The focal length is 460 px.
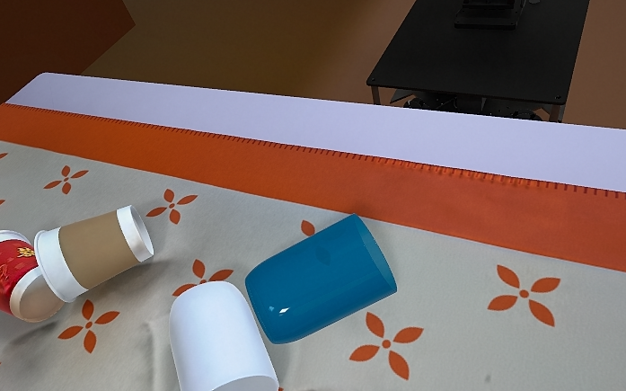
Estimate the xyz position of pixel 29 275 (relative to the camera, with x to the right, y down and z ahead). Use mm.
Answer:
(-252, 71, 404)

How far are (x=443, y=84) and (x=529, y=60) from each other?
0.738ft

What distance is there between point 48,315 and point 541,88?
110.9 centimetres

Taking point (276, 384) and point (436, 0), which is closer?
point (276, 384)

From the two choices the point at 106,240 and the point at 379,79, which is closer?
the point at 106,240

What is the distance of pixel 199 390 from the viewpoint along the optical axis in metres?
0.295

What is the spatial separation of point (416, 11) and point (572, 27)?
0.456m

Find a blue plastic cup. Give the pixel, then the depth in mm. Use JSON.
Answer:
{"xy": [313, 288], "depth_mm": 330}

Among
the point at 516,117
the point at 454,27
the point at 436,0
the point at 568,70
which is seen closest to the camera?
the point at 568,70

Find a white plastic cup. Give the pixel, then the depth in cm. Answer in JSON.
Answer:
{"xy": [223, 351], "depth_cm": 31.0}

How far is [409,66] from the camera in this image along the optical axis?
1.278 m

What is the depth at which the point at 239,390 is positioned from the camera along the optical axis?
13.66 inches

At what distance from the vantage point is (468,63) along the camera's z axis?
4.037 ft

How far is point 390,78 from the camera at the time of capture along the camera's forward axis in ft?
4.144

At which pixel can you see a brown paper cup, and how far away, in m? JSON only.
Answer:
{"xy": [127, 239], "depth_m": 0.418}

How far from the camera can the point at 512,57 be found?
120.4cm

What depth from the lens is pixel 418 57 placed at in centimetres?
129.7

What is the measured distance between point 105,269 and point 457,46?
1167 mm

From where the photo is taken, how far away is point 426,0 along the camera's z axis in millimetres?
1496

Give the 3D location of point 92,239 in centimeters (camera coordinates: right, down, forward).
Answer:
(-19.8, 4.0, 41.0)
